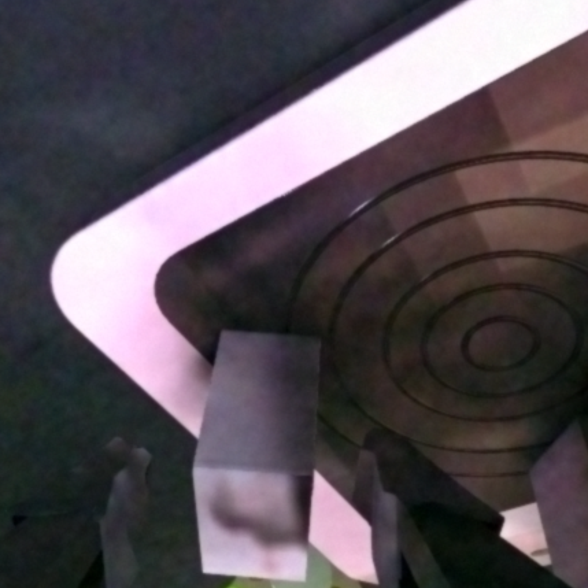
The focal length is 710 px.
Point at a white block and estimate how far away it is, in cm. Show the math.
Position in the image: (255, 414)
Edge pixels: (246, 576), (263, 332)
Size in the image = sqrt((263 - 246)^2 + (576 - 332)^2) = 245 px
Physical size: about 5.0 cm
Depth = focal length * physical size / size in the image = 710 * 5.0 / 245 = 14.5 cm
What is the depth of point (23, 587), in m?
0.096
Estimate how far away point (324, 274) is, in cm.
14.6
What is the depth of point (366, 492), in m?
0.137
